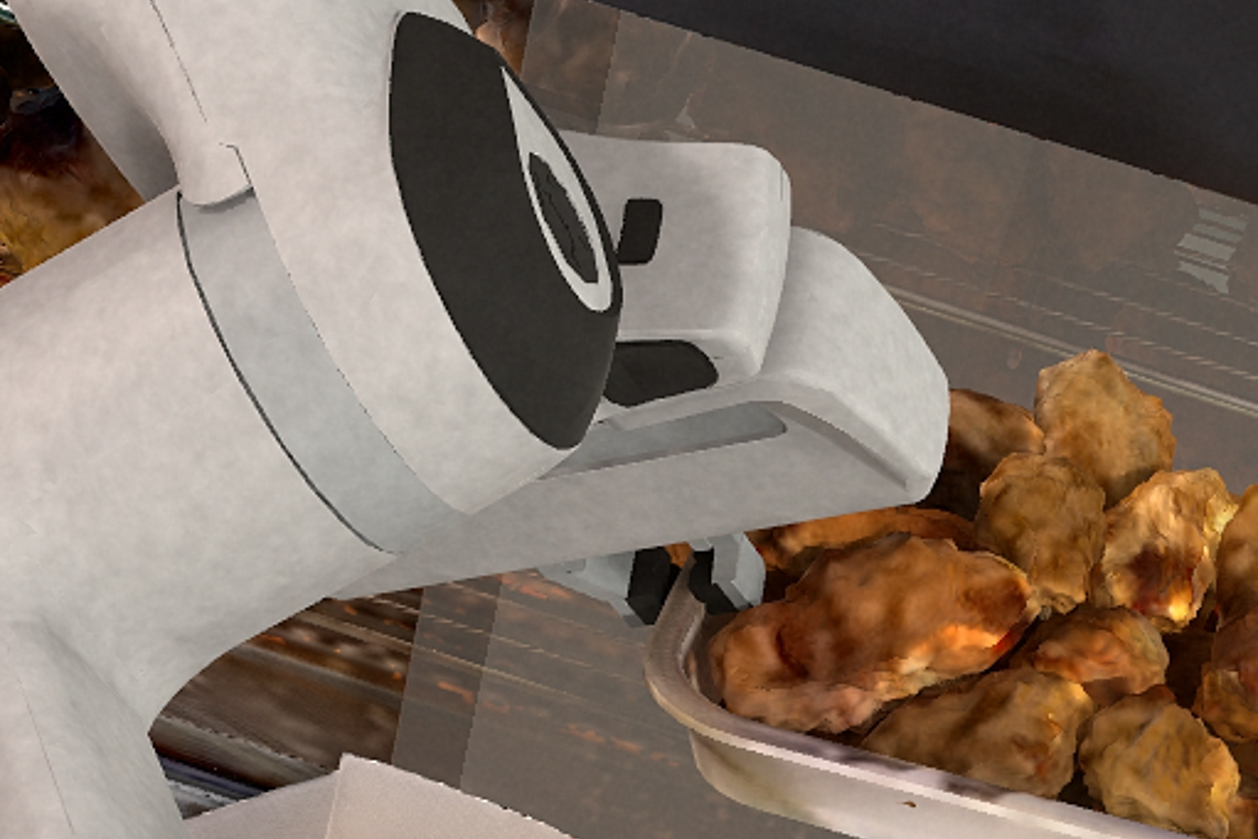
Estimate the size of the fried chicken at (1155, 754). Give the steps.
True span ≈ 4.6 cm
Endpoints: (1075, 733), (1240, 777)
Span in pixels = √((1240 - 1075)² + (777 - 733)²) = 171 px
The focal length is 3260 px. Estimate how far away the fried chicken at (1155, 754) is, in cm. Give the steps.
Depth = focal length · true span / span in pixels = 3260 · 4.6 / 171 = 87.7 cm
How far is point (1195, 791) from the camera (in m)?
0.87
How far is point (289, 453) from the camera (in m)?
0.69
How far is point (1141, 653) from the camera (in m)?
0.93
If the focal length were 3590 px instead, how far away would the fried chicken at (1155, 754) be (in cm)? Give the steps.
Depth = focal length · true span / span in pixels = 3590 · 4.6 / 171 = 96.6 cm
